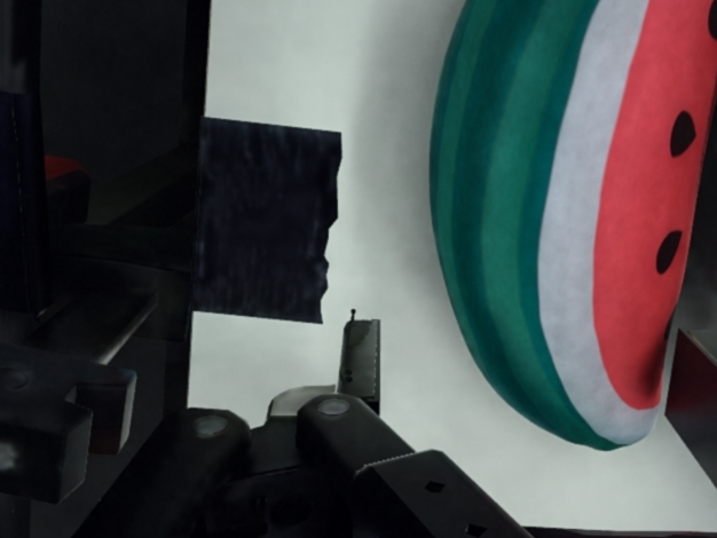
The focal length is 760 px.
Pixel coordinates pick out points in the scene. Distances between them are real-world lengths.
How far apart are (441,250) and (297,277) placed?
0.049 m

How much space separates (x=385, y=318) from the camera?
19.6 cm

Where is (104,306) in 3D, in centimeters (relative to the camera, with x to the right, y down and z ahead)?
(-6.7, 1.0, 20.2)

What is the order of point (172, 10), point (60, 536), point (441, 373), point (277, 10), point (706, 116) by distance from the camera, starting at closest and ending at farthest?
point (706, 116) < point (277, 10) < point (441, 373) < point (172, 10) < point (60, 536)

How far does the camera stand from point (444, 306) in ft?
0.637

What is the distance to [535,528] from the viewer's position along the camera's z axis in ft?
0.316

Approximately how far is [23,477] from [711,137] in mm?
165

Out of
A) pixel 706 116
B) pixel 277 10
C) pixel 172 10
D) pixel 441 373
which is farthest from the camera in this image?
pixel 172 10

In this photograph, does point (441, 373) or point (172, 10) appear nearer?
point (441, 373)

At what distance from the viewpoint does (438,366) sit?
0.199 meters

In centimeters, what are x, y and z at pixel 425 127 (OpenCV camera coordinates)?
(1.6, -3.4, 18.2)

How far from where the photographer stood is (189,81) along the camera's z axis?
0.857 m

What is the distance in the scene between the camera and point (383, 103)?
181mm

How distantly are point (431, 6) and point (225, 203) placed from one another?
0.222ft

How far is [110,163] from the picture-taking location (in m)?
0.969

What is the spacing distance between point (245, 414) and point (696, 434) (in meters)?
0.113

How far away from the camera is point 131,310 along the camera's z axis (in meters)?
0.202

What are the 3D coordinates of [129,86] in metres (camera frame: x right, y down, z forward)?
(-0.279, -0.223, 0.941)

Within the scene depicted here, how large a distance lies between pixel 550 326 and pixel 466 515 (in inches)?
2.67

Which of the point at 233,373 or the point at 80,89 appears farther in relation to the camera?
the point at 80,89

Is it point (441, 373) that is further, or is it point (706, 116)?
point (441, 373)

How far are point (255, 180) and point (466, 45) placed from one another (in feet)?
0.215

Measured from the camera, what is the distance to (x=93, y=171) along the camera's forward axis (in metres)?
0.973
